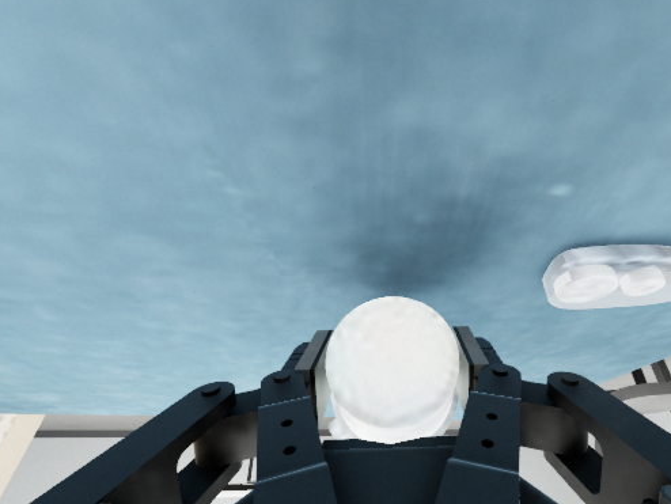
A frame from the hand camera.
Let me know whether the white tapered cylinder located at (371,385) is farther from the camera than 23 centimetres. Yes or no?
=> No.
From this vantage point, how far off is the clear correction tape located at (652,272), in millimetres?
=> Around 120 millimetres.
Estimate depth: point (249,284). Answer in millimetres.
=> Around 177 millimetres.
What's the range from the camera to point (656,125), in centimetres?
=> Estimated at 8.6 centimetres.
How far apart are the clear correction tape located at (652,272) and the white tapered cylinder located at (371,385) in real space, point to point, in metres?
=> It's about 0.117 metres.
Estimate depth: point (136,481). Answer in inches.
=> I'd say 3.2 inches.
